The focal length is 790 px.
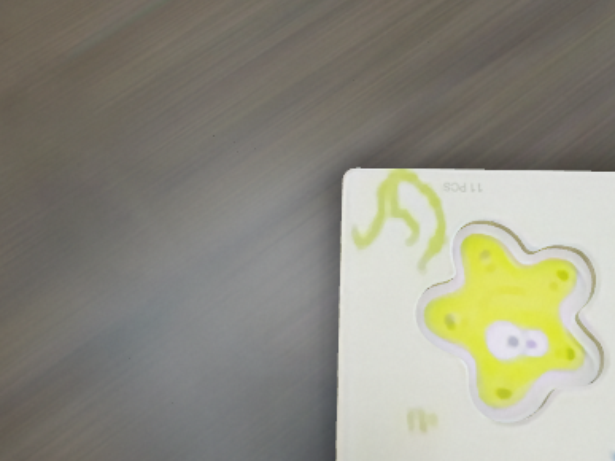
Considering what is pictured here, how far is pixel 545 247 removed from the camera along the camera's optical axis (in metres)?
0.21

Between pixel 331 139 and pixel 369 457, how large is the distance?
0.09 metres

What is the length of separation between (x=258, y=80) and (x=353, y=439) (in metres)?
0.11

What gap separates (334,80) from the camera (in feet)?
0.77

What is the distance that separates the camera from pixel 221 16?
0.796ft

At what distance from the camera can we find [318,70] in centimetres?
23.7

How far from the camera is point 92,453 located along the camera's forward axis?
8.13 inches

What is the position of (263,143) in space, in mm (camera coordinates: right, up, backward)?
(-13, 26, -230)

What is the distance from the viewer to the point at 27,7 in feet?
0.80

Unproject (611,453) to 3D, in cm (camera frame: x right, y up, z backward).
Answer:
(7.5, -5.5, -19.8)

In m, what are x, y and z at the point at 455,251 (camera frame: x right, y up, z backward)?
(0.041, -0.006, -0.217)

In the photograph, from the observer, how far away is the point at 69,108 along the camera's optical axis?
9.23 inches

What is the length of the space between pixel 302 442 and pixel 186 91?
0.350ft

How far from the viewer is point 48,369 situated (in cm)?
21.3

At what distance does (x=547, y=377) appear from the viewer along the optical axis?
0.21 m

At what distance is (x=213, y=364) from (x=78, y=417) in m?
0.04
